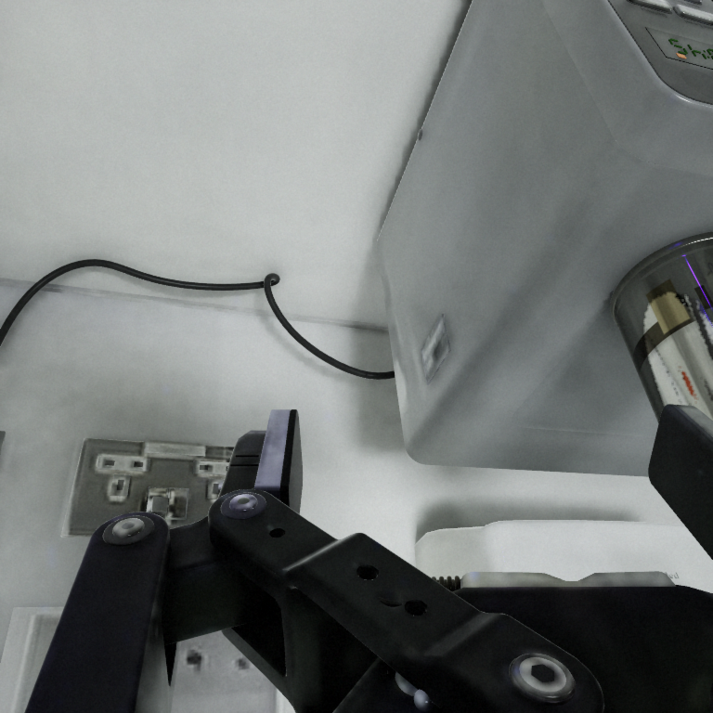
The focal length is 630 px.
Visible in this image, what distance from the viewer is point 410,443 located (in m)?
0.448

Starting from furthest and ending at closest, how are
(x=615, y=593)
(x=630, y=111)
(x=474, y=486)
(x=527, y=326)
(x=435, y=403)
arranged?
(x=474, y=486) → (x=435, y=403) → (x=527, y=326) → (x=630, y=111) → (x=615, y=593)

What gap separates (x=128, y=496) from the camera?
1.673ft

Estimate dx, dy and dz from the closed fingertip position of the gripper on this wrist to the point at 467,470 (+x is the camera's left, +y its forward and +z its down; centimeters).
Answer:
(-8.1, 45.8, 9.6)

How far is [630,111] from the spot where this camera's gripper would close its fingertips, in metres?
0.158

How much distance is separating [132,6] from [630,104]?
33.9 cm

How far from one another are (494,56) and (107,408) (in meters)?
0.416

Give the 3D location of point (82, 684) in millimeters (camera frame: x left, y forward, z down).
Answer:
(32, 74, 38)

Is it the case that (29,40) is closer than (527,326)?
No

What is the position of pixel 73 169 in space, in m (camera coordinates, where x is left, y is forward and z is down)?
(0.231, 0.515, -0.153)

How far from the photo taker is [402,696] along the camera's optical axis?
0.243 ft

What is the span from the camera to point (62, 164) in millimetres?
511

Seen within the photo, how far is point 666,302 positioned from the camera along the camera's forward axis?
0.920ft

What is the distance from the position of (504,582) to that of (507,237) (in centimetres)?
26.8

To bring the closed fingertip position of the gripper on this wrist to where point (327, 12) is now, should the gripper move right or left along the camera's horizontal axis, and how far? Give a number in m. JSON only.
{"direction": "left", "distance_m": 0.049}

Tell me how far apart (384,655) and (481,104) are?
0.370 m

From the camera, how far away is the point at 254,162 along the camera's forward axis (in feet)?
1.726

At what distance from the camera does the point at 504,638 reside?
71mm

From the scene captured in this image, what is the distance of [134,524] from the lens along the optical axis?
0.101 metres

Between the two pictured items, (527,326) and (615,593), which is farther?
(527,326)

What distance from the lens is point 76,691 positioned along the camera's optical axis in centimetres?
7.3

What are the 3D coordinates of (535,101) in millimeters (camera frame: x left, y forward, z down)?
(-91, 322, -130)

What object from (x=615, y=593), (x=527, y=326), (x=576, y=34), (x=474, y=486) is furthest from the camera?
(x=474, y=486)

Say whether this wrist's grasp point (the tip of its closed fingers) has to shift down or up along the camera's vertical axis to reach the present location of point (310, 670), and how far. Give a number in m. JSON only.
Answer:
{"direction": "down", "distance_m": 0.032}

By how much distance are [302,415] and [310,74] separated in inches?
11.85

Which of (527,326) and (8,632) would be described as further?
(8,632)

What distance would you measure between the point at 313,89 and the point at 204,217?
0.156 meters
